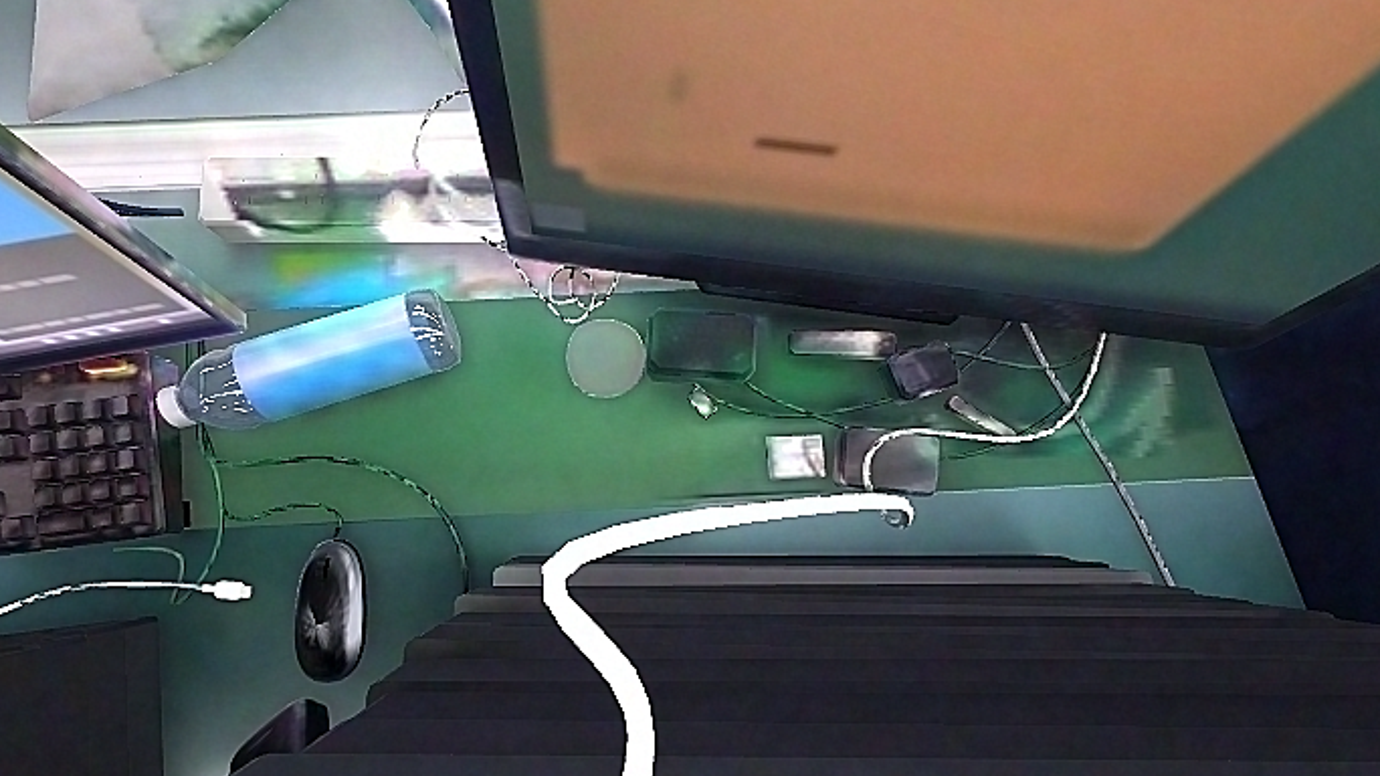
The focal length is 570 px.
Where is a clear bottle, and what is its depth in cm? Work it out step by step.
Position in the image: (364, 346)
Endpoints: (178, 405), (454, 322)
Size in the image = sqrt((454 - 178)^2 + (405 - 322)^2) = 288 px
Actual size: about 20.4 cm
Depth = focal length * actual size / size in the image = 570 * 20.4 / 288 = 40.4 cm
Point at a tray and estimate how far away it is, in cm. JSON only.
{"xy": [1102, 706], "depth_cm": 16.3}
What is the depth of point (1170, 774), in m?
0.109
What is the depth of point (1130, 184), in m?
0.268
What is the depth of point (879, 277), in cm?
34.9
